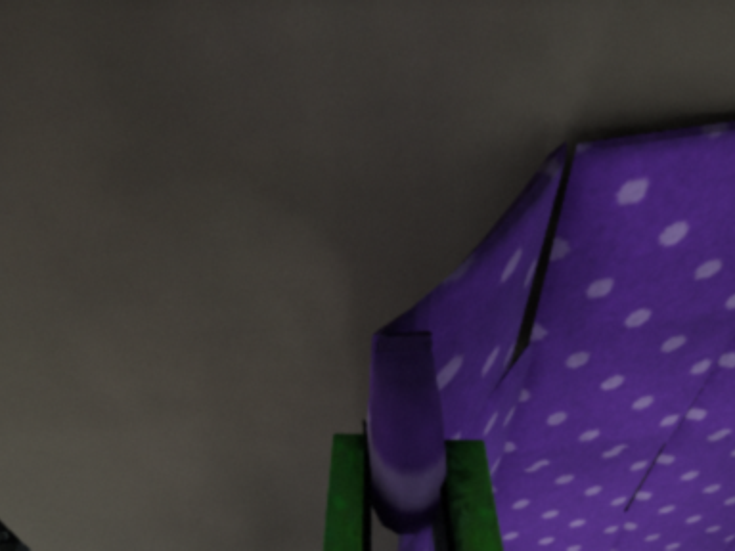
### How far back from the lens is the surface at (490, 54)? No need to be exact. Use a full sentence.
From the viewpoint of this photo, the surface at (490, 54) is 14 cm away.

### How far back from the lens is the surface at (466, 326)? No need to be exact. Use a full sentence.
From the viewpoint of this photo, the surface at (466, 326) is 13 cm away.

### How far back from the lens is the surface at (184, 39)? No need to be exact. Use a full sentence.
From the viewpoint of this photo, the surface at (184, 39) is 13 cm away.

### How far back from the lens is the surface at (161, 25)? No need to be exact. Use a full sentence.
From the viewpoint of this photo, the surface at (161, 25) is 12 cm away.

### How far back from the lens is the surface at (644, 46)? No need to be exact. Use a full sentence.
From the viewpoint of this photo, the surface at (644, 46) is 14 cm away.

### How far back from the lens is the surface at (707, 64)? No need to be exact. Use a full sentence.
From the viewpoint of this photo, the surface at (707, 64) is 14 cm away.

